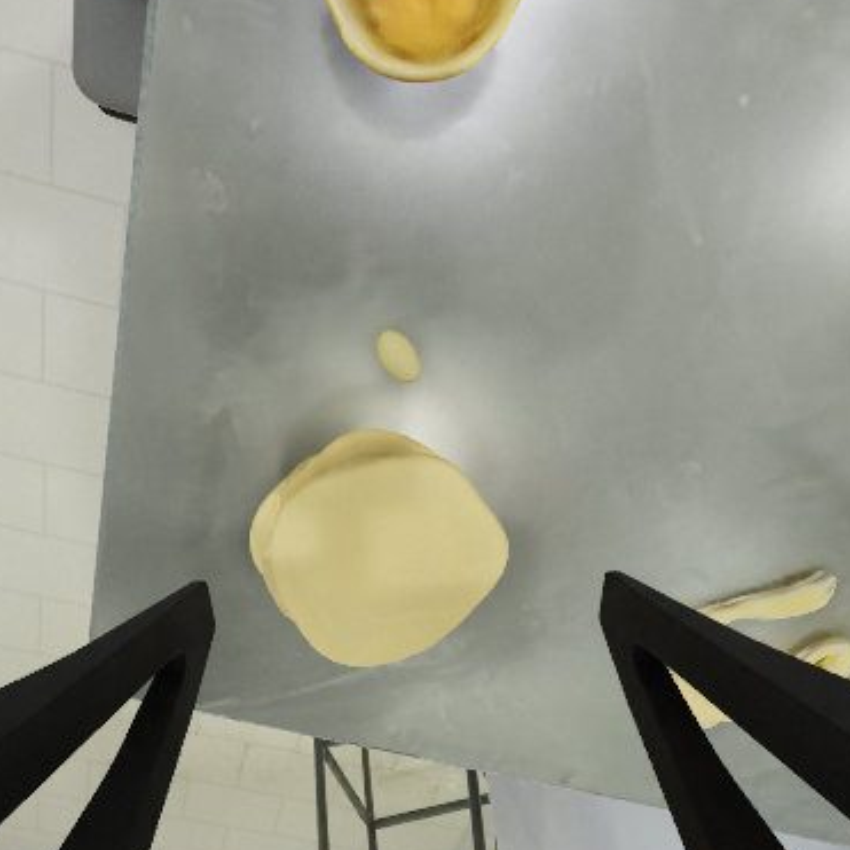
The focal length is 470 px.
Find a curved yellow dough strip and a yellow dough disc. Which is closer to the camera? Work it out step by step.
Curved yellow dough strip: at (812, 589), depth ≈ 19.1 cm
Yellow dough disc: at (388, 569), depth ≈ 15.6 cm
Comparison: 15.6 < 19.1
Closer to the camera: yellow dough disc
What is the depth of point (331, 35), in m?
0.135
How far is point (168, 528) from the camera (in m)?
0.193
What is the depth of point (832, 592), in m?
0.192
